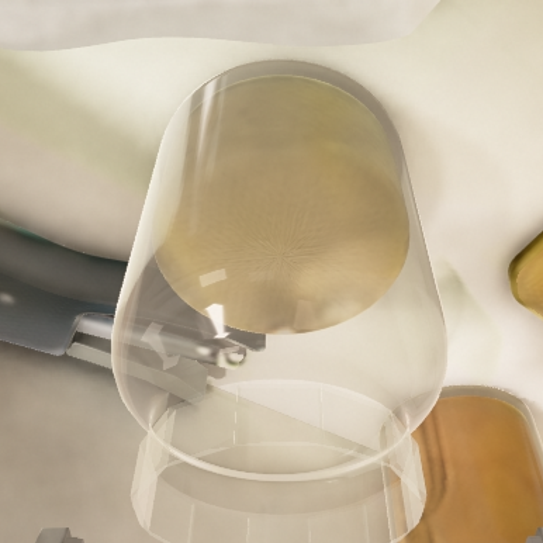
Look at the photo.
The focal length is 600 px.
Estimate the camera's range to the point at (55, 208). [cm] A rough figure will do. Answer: I'd say 22 cm.
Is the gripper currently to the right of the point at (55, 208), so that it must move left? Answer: yes
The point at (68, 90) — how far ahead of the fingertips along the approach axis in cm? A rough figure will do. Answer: I'd say 11 cm.
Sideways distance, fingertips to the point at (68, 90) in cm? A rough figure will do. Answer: That's 7 cm left.
